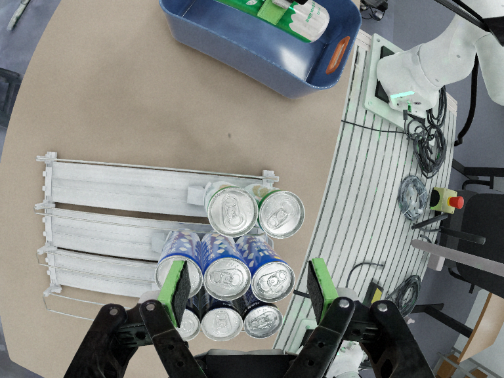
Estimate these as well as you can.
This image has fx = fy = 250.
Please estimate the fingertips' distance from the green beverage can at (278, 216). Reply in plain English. Something like 11.6 centimeters.
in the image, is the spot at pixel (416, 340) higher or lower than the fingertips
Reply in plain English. The spot at pixel (416, 340) is lower in the image.
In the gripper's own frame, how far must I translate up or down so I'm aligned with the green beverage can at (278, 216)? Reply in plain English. Shift 1.9 centimeters down.
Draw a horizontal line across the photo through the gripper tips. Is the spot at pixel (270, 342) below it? Yes.
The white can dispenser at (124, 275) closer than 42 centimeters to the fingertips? yes
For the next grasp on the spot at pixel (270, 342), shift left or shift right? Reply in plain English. That's right.
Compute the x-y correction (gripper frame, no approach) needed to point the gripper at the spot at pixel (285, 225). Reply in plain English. It's 4.1 centimeters to the right and 3.0 centimeters down in the gripper's frame.
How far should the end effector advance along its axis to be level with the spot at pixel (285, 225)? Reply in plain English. I'd say 10.9 centimeters.
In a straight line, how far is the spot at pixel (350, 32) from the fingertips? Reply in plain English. Looks like 39.3 centimeters.
